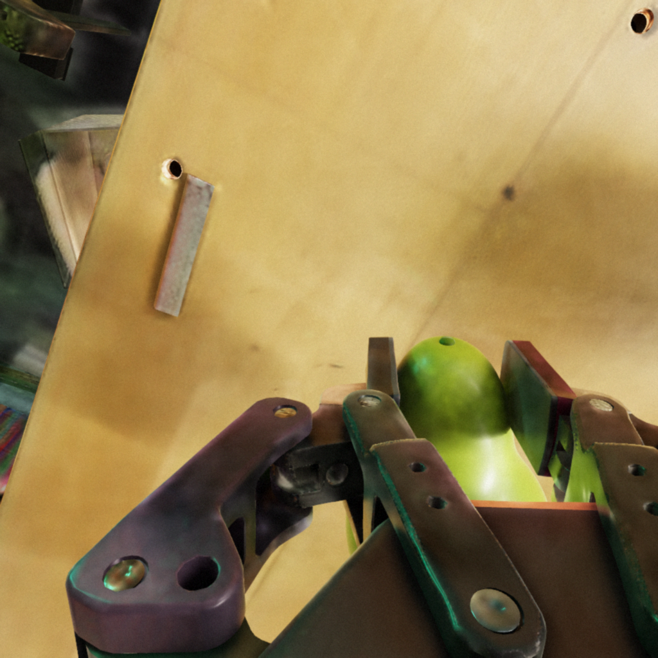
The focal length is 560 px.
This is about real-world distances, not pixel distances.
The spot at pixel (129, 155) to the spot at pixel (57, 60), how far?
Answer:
Roughly 83.5cm.
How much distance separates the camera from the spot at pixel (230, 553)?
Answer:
That's 7.9cm.
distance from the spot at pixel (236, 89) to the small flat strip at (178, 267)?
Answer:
About 7.3cm, straight-line.
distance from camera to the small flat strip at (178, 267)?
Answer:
Its depth is about 23.0cm.
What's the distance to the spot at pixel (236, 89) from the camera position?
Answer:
Estimated at 20.3cm.
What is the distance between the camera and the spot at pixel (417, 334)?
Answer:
Somewhere near 24.5cm.
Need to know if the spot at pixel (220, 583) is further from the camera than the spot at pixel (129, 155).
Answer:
nope
